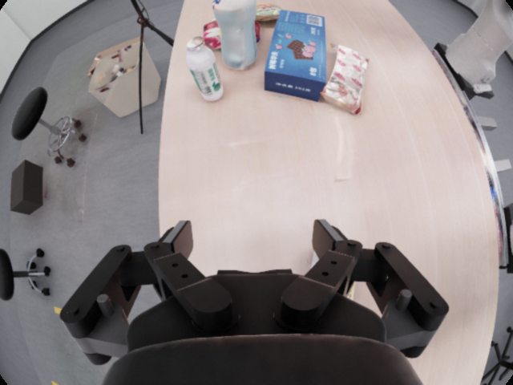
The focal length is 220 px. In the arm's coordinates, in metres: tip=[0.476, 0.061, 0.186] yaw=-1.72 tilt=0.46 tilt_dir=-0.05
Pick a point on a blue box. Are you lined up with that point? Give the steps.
Blue box: pixel (307, 70)
Spot straight below the gripper: (257, 235)
Error right in the image ≈ 0.083 m
Error up in the image ≈ 0.245 m
Image right, in the arm's axes = (cos(yaw), sin(yaw)) = (cos(-1.72), sin(-1.72)) = (-0.149, -0.989)
Image up, in the arm's axes = (-sin(yaw), cos(yaw)) = (0.989, -0.149)
Move = error right × image right + error up × image up = 0.083 × (-0.149, -0.989) + 0.245 × (0.989, -0.149) = (0.230, -0.119) m
Goal = tip + move = (0.476, 0.061) + (0.230, -0.119) = (0.706, -0.058) m
Length of the move = √(0.230² + (-0.119)²) = 0.259 m
Lined up (within 0.02 m)? 0.259 ≥ 0.02, so no
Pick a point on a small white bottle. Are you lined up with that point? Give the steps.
Small white bottle: pixel (198, 68)
Spot straight below the gripper: (257, 235)
Error right in the image ≈ -0.076 m
Error up in the image ≈ 0.219 m
Image right, in the arm's axes = (cos(yaw), sin(yaw)) = (cos(-1.72), sin(-1.72)) = (-0.149, -0.989)
Image up, in the arm's axes = (-sin(yaw), cos(yaw)) = (0.989, -0.149)
Move = error right × image right + error up × image up = -0.076 × (-0.149, -0.989) + 0.219 × (0.989, -0.149) = (0.228, 0.043) m
Goal = tip + move = (0.476, 0.061) + (0.228, 0.043) = (0.704, 0.104) m
Length of the move = √(0.228² + 0.043²) = 0.232 m
Lined up (within 0.02 m)? 0.232 ≥ 0.02, so no
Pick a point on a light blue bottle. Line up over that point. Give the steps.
Light blue bottle: pixel (232, 37)
Spot straight below the gripper: (257, 235)
Error right in the image ≈ -0.033 m
Error up in the image ≈ 0.298 m
Image right, in the arm's axes = (cos(yaw), sin(yaw)) = (cos(-1.72), sin(-1.72)) = (-0.149, -0.989)
Image up, in the arm's axes = (-sin(yaw), cos(yaw)) = (0.989, -0.149)
Move = error right × image right + error up × image up = -0.033 × (-0.149, -0.989) + 0.298 × (0.989, -0.149) = (0.300, -0.012) m
Goal = tip + move = (0.476, 0.061) + (0.300, -0.012) = (0.776, 0.049) m
Length of the move = √(0.300² + (-0.012)²) = 0.300 m
Already lined up (within 0.02 m)? 0.300 ≥ 0.02, so no
